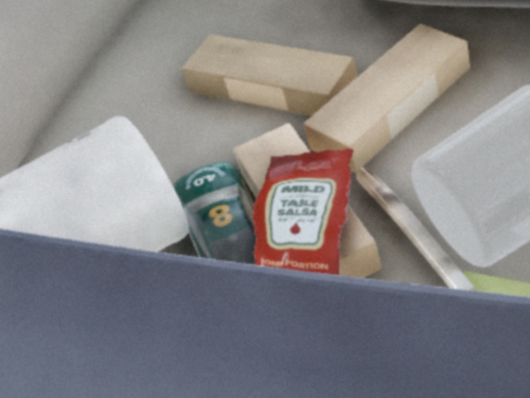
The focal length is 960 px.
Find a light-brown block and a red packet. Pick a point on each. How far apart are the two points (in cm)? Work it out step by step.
Light-brown block: at (379, 97), depth ≈ 38.2 cm
Red packet: at (304, 203), depth ≈ 33.7 cm
Offset in the image plane ≈ 4.8 cm
Depth offset = 38.2 - 33.7 = 4.5 cm
Distance = √(offset in the image plane² + depth offset²) = √(4.8² + 4.5²) = 6.6 cm
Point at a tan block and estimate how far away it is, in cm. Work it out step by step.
Pixel: (247, 77)
Edges: (264, 107), (273, 45)
Span in the image = √((273 - 264)² + (107 - 45)²) = 63 px
Actual span ≈ 2.9 cm
Distance = focal length · actual span / span in the image = 960 · 2.9 / 63 = 44.2 cm
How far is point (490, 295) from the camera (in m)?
0.179
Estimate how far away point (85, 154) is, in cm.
33.9
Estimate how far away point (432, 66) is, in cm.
38.9
